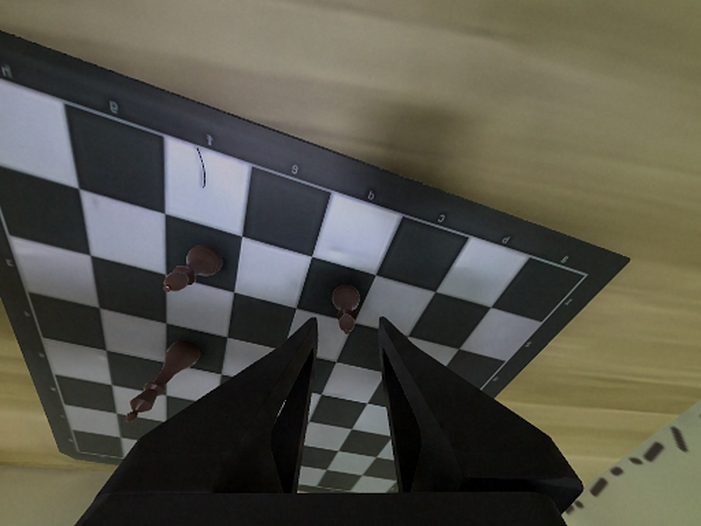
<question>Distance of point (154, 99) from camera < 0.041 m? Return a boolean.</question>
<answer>false</answer>
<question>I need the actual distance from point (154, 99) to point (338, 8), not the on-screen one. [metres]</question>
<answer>about 0.083 m</answer>
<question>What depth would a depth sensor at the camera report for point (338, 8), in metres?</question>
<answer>about 0.092 m</answer>
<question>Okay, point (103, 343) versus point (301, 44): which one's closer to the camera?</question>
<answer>point (301, 44)</answer>
